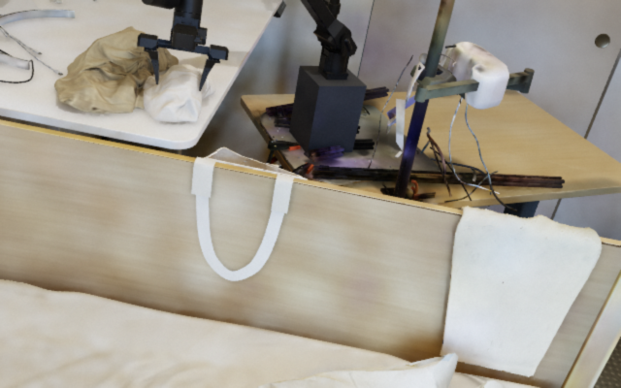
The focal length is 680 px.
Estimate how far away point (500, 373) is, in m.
1.455
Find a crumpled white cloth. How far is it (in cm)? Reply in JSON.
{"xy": [179, 85], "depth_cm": 144.0}
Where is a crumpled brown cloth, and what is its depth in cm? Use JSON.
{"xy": [100, 70], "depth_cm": 150.9}
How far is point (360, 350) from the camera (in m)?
1.407
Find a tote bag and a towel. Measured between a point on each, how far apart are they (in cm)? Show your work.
Tote bag: at (285, 186), depth ≈ 127.2 cm
Towel: at (510, 272), depth ≈ 129.2 cm
Offset across the image ≈ 45.8 cm
Depth offset = 129.2 - 127.2 = 2.0 cm
Straight-line distance = sqrt(offset across the image^2 + depth offset^2) = sqrt(45.8^2 + 2.0^2) = 45.8 cm
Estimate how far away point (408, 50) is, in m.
2.787
